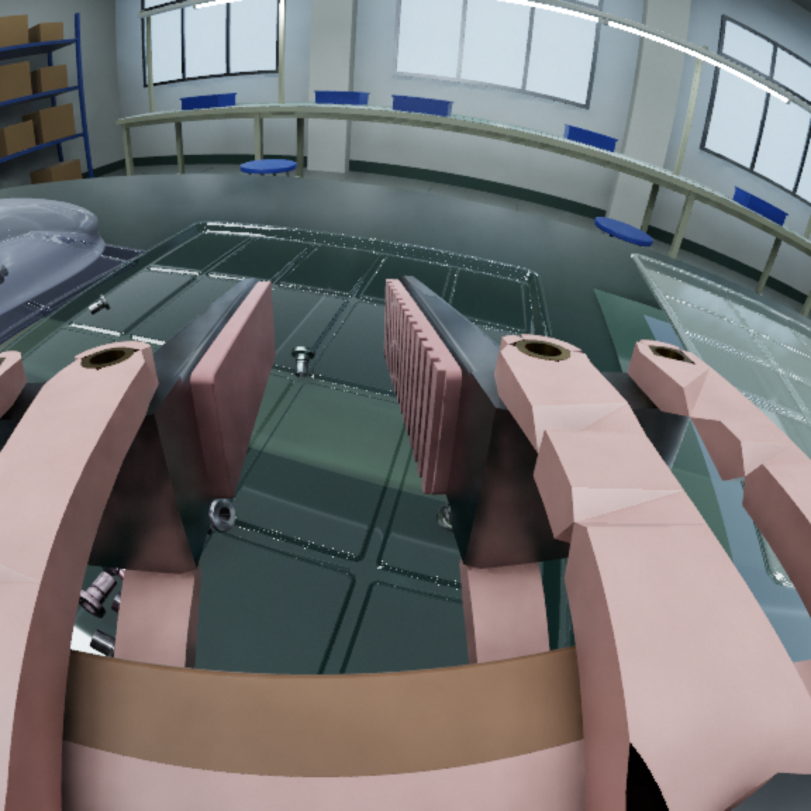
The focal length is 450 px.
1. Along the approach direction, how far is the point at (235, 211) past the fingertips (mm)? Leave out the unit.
289
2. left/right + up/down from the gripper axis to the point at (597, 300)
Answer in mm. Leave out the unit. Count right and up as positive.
(174, -26)
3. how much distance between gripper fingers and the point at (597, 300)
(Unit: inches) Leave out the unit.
9.1
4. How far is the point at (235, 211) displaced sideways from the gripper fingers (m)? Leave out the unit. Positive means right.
-0.082
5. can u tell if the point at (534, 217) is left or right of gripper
right
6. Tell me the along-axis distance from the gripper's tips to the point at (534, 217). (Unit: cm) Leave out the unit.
33.4
